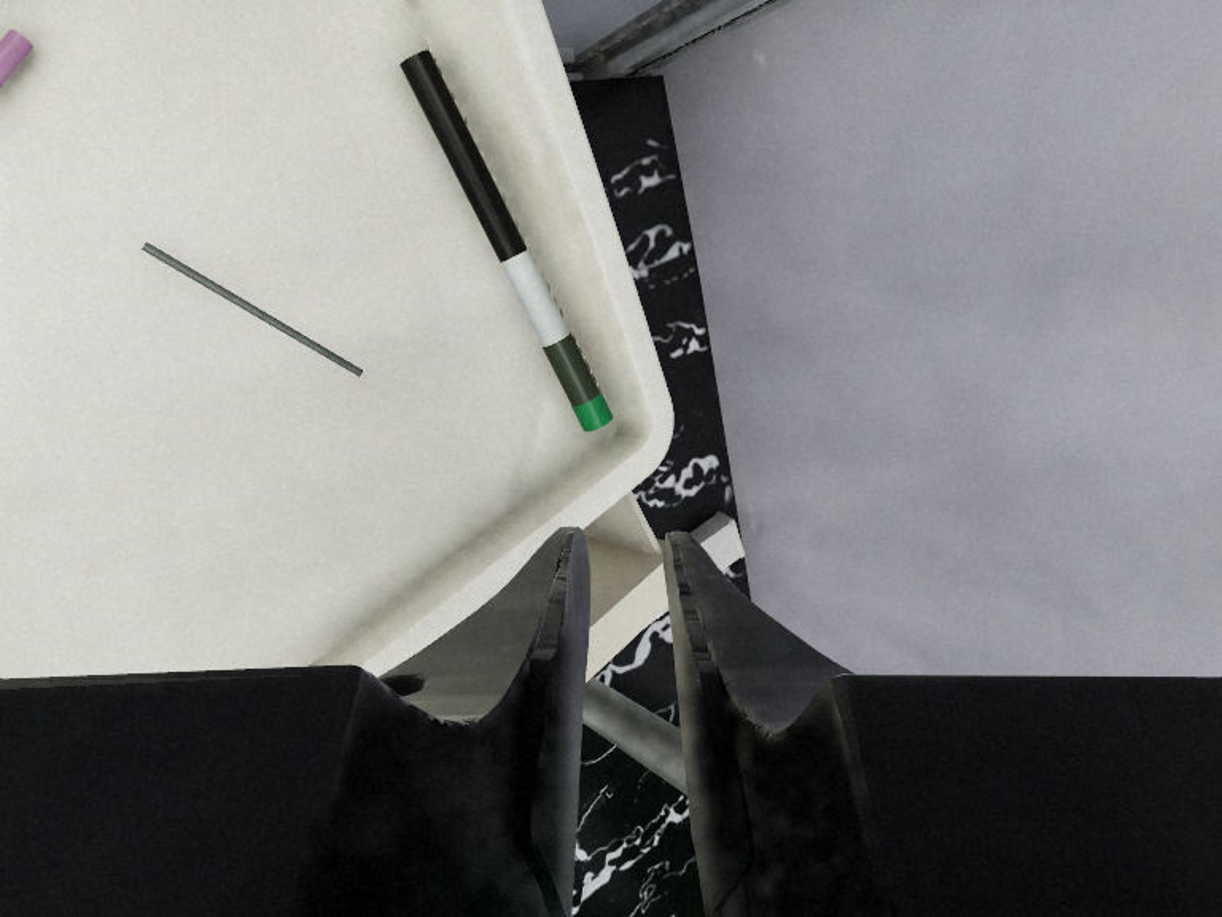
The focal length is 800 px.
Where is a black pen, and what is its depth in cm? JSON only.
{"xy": [546, 320], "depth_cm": 23.6}
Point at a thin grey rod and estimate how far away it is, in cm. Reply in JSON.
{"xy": [330, 354], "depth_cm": 20.8}
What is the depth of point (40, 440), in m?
0.176
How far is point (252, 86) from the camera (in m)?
0.196
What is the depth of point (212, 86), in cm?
19.1
